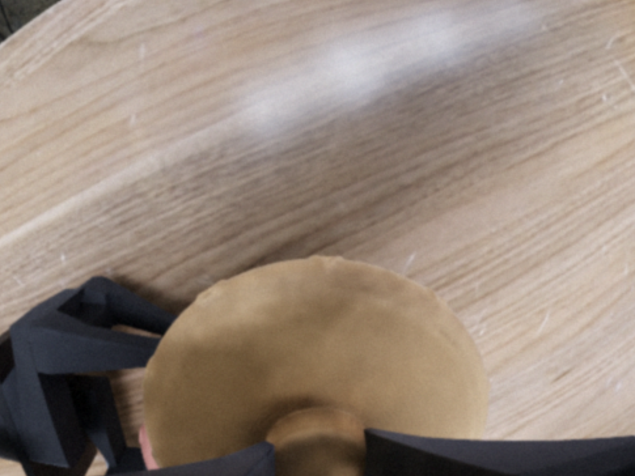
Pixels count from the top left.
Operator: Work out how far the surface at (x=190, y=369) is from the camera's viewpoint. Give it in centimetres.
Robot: 9.2cm.
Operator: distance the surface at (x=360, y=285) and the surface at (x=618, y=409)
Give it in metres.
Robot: 0.297m.
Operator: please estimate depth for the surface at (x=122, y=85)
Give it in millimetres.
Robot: 194mm.
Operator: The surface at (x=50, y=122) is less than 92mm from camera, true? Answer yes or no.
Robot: No.
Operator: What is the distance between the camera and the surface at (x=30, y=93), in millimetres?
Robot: 192mm.
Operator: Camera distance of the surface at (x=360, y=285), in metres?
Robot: 0.091m.
